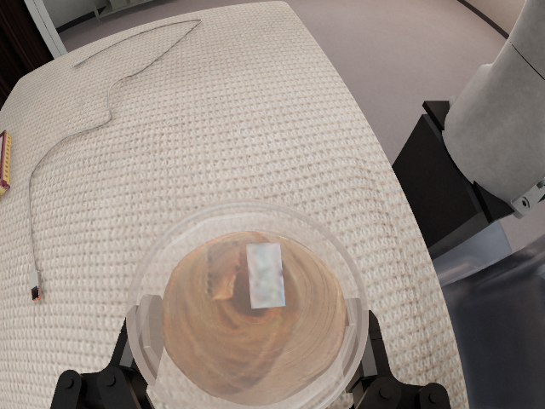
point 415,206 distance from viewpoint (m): 0.35
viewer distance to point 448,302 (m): 0.33
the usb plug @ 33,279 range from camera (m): 0.18
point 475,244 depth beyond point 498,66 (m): 0.40
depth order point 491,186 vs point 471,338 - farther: point 471,338
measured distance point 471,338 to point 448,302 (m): 0.07
